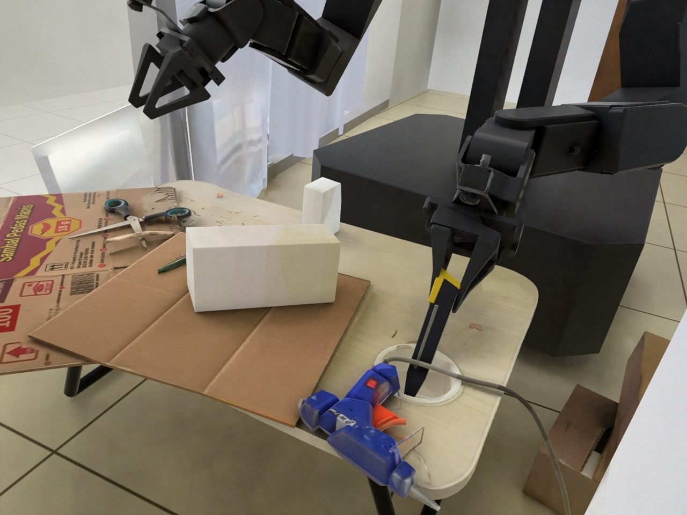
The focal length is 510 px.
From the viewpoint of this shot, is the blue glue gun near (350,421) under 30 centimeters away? No
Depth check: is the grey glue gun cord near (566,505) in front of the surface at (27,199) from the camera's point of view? Yes
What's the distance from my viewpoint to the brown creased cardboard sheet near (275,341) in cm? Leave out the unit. 49.9
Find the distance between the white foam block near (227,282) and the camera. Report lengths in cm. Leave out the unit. 51.9
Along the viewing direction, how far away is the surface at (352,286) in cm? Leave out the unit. 60.3
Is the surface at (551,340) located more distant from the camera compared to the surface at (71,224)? Yes
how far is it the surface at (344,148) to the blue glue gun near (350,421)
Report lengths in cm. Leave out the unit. 74.4
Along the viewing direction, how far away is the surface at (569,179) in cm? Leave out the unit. 100.4
